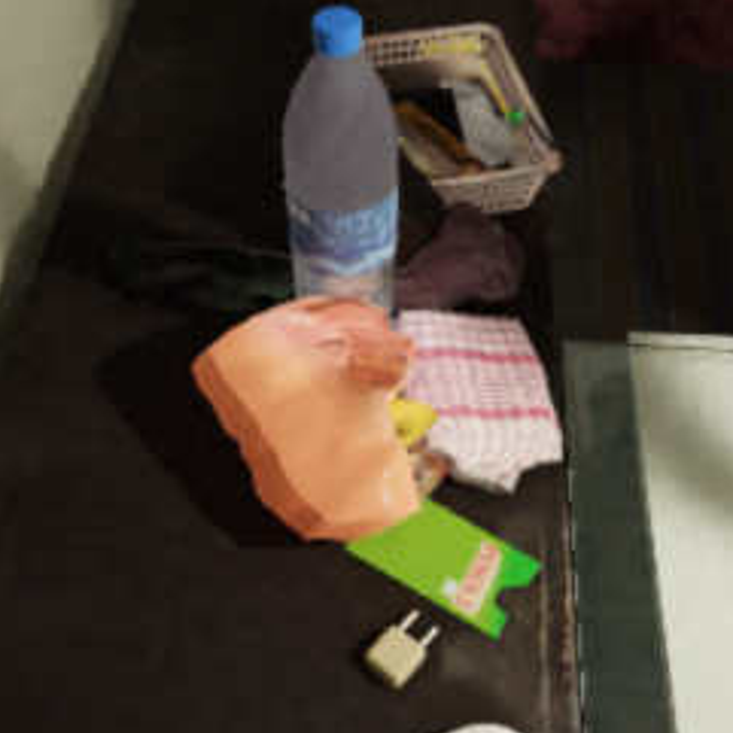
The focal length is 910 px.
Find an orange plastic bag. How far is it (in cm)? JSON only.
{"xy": [360, 451], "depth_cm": 66.4}
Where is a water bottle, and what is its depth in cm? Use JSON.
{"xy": [330, 238], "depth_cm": 66.6}
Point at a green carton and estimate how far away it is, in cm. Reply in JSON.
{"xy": [466, 582], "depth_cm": 68.8}
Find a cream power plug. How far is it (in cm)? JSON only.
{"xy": [384, 661], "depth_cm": 64.1}
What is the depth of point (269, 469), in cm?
67.3
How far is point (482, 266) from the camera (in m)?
0.829
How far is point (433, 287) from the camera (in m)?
0.835
